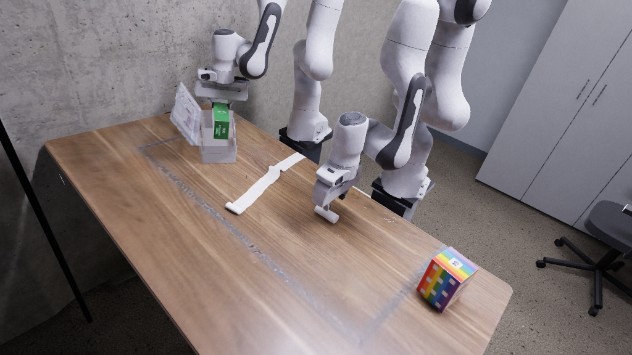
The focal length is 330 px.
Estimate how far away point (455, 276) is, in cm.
76.6
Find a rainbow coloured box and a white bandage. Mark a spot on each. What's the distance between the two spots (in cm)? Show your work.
Rainbow coloured box: at (437, 290), depth ≈ 81.5 cm
White bandage: at (276, 172), depth ≈ 120.0 cm
Difference across the image ≈ 54.2 cm
Depth difference = 120.0 − 81.5 = 38.5 cm
Distance = √(difference across the image² + depth difference²) = √(54.2² + 38.5²) = 66.5 cm
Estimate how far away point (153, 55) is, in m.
1.32
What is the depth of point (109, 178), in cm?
106.5
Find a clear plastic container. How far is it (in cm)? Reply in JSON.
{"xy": [186, 111], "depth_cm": 125.0}
